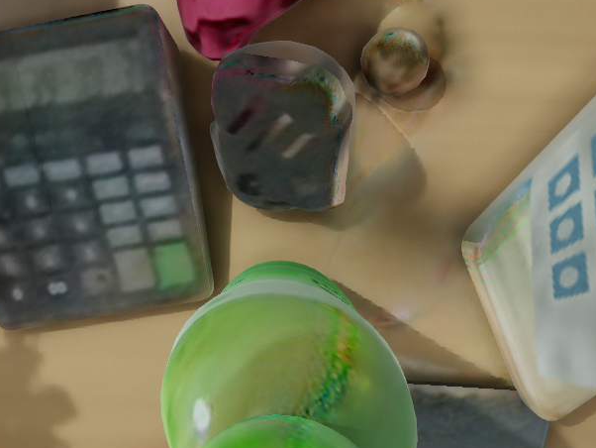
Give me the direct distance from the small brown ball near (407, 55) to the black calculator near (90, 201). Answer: 18.1 cm
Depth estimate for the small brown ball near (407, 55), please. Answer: 25.4 cm
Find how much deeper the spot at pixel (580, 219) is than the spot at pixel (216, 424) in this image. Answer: 14.9 cm
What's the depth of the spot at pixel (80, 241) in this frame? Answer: 25.7 cm
